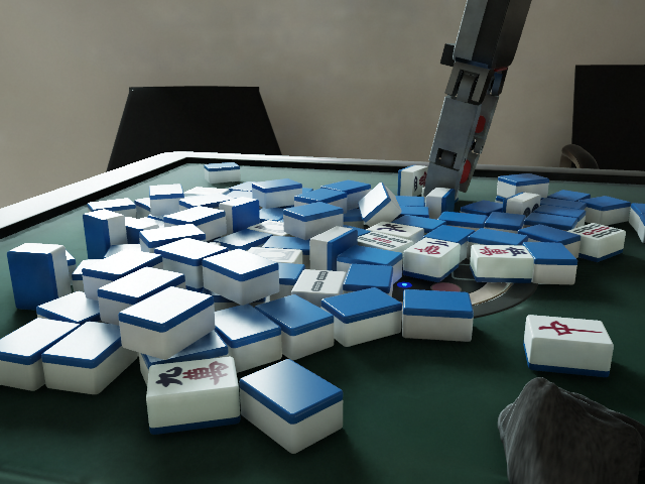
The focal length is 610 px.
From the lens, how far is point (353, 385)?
350 millimetres

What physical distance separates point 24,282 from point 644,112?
1694 millimetres

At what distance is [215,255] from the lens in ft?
1.415

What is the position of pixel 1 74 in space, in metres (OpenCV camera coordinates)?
(-1.000, -0.523, 1.889)

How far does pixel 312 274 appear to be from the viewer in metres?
0.457

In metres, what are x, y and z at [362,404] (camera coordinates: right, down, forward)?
(0.022, 0.089, 0.331)

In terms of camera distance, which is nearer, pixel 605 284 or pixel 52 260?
pixel 52 260

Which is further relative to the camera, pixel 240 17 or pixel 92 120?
pixel 92 120

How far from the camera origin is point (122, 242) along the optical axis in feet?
1.754

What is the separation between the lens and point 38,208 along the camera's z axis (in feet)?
2.260

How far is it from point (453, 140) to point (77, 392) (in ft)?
1.522

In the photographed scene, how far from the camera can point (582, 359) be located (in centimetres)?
35.6

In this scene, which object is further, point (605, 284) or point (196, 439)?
point (605, 284)

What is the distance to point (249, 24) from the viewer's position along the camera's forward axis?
1785 millimetres

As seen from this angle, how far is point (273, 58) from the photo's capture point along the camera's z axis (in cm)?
180.9

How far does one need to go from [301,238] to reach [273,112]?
4.542 feet

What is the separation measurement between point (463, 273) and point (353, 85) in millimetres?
1384

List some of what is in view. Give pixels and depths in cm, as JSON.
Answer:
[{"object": "loose tile", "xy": [40, 275], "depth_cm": 43.9}]
